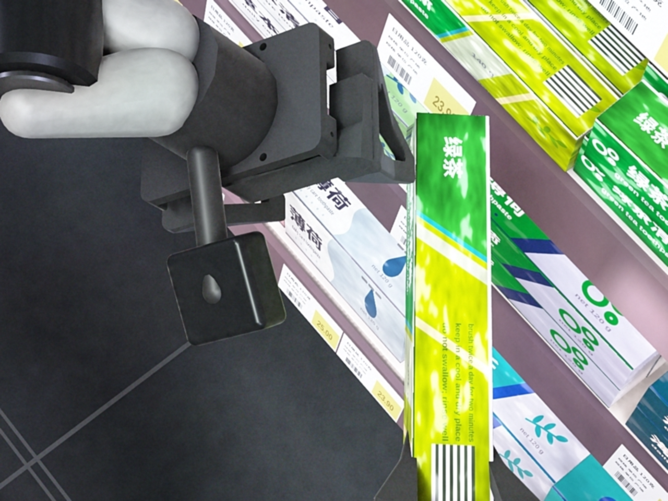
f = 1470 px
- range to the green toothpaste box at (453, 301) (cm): 73.4
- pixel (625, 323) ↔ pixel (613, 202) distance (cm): 16.2
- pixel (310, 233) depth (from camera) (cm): 133.0
